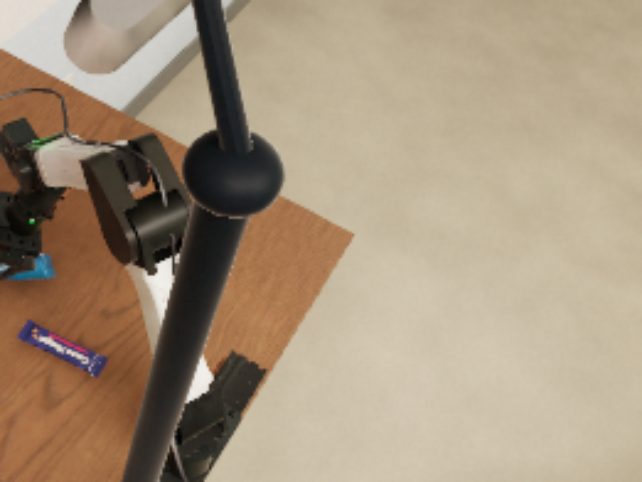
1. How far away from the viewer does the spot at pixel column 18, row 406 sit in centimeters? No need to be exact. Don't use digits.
one hundred fourteen centimetres
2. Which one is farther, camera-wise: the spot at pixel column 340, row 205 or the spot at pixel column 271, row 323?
the spot at pixel column 340, row 205
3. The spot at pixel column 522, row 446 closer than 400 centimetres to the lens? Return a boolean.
true
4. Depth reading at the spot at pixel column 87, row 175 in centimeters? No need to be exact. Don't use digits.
eighty-nine centimetres
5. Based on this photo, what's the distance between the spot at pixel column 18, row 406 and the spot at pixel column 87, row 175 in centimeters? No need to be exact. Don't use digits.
forty-three centimetres
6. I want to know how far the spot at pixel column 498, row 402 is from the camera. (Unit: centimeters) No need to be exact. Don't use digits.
two hundred thirty-two centimetres
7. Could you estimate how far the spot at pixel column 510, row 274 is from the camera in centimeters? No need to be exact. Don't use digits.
two hundred sixty-two centimetres
